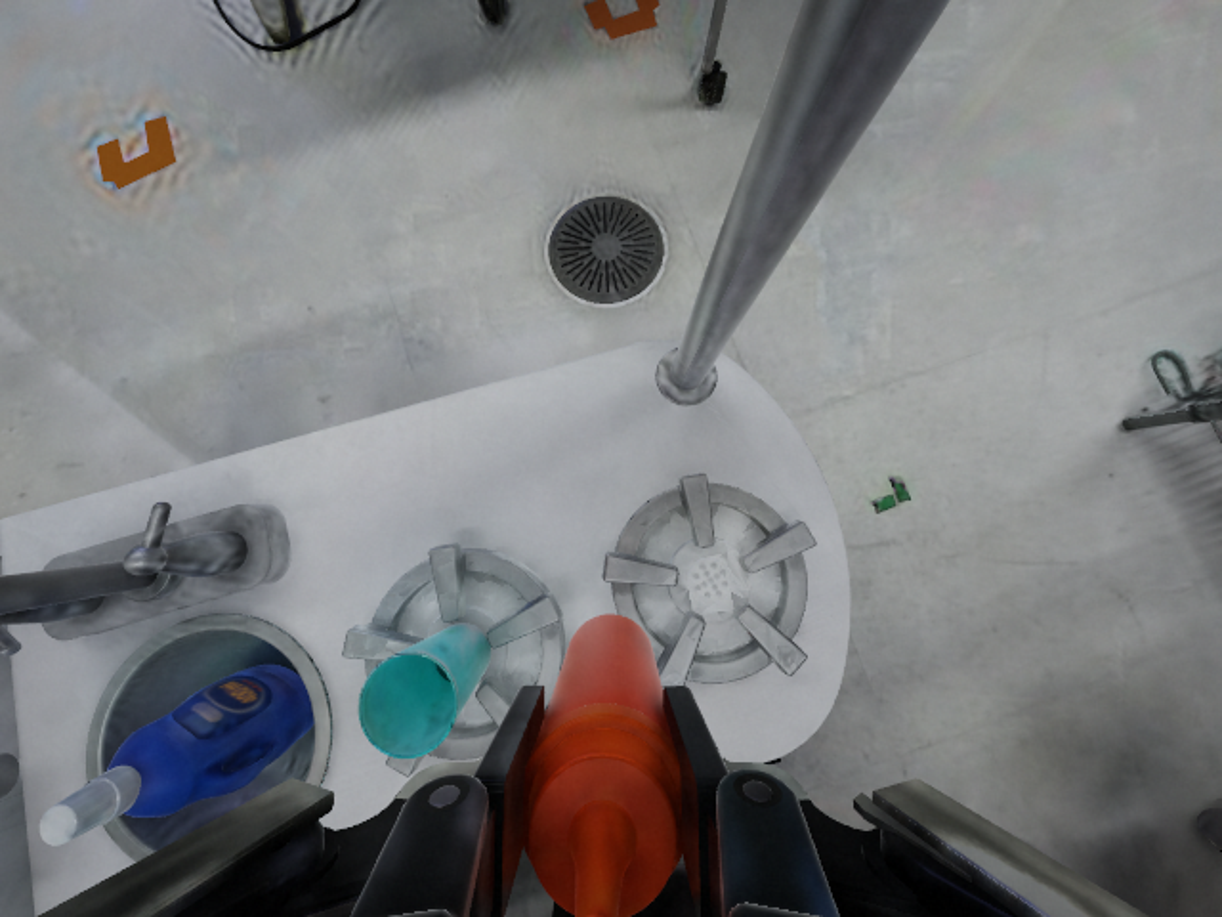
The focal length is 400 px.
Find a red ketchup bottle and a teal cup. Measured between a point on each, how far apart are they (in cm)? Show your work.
Red ketchup bottle: at (579, 809), depth: about 7.2 cm
Teal cup: at (442, 682), depth: about 25.2 cm
Difference across the image: about 12.9 cm
Depth difference = 25.2 - 7.2 = 18.0 cm
Straight-line distance = sqrt(difference across the image^2 + depth difference^2) = sqrt(12.9^2 + 18.0^2) = 22.1 cm
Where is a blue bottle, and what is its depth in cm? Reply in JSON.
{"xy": [203, 767], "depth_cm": 23.8}
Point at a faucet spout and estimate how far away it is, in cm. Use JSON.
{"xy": [50, 589], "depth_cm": 21.0}
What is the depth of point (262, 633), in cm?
27.1
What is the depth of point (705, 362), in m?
0.231
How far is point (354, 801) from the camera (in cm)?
26.2
